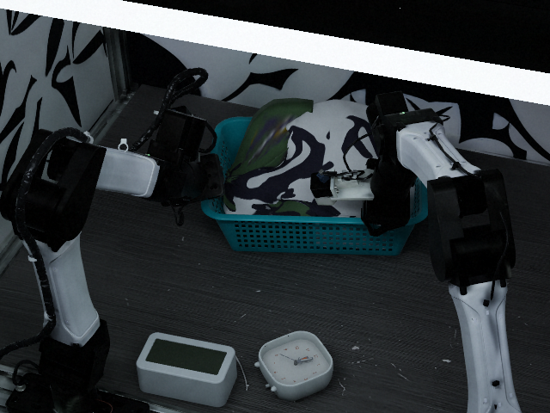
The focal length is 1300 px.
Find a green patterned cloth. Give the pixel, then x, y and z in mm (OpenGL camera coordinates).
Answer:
(259, 147), at (-26, 97, -2147)

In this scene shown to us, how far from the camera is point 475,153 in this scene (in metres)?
2.292

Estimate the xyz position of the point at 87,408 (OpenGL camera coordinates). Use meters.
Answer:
(-0.264, -0.283, -1.832)

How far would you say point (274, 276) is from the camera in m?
2.069

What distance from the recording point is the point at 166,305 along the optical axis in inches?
79.85

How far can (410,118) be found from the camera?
1.764 m

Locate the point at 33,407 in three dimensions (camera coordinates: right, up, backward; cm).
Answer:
(-34.8, -28.8, -187.3)

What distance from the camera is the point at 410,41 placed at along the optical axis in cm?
91.9

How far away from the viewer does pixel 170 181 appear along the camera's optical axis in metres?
1.836

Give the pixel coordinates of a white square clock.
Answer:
(283,365)

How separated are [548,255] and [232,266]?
20.05 inches

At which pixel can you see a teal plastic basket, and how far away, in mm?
[224, 224], 2052 mm

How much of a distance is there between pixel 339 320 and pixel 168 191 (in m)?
0.352

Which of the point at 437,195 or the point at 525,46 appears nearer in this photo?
the point at 525,46

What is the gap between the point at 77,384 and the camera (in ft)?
5.897

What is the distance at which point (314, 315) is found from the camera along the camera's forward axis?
6.566 feet

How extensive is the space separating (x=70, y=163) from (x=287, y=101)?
63.3cm

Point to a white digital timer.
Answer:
(216, 372)

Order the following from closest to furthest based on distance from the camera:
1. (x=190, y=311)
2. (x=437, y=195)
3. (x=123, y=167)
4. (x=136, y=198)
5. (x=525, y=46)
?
(x=525, y=46) < (x=437, y=195) < (x=123, y=167) < (x=190, y=311) < (x=136, y=198)

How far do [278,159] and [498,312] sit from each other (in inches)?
24.75

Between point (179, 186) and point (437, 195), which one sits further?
point (179, 186)
